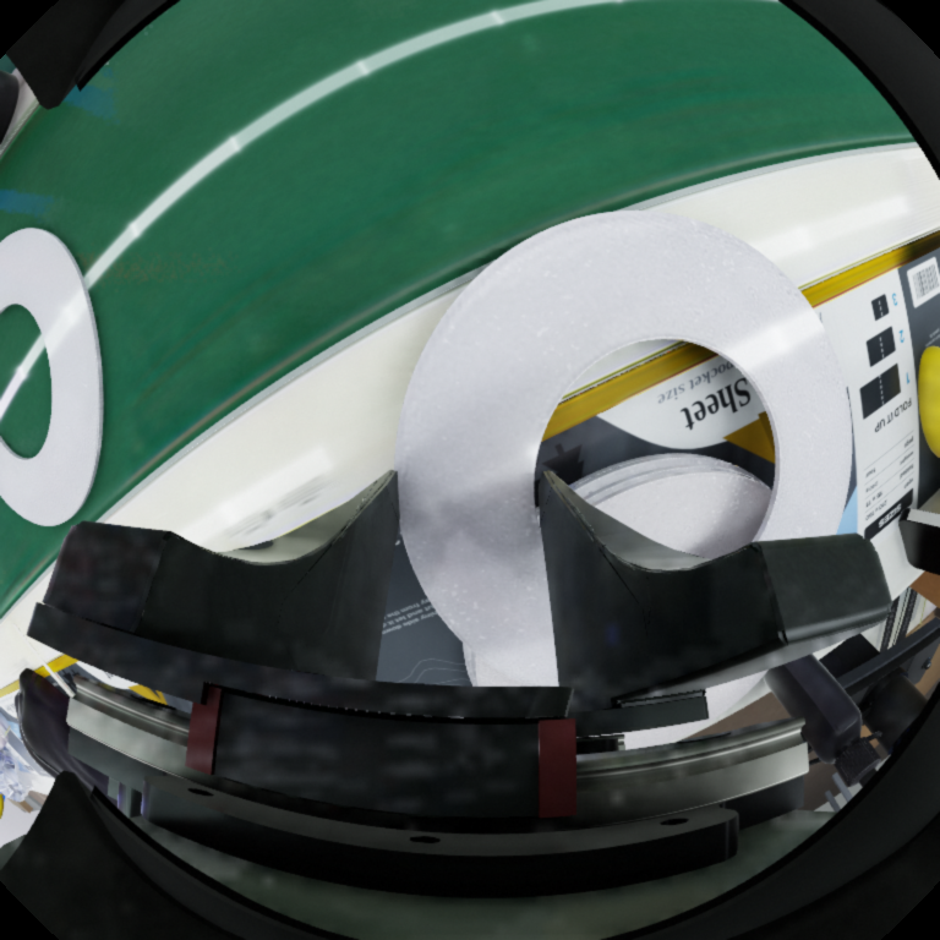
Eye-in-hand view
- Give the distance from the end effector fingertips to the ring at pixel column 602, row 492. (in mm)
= 65
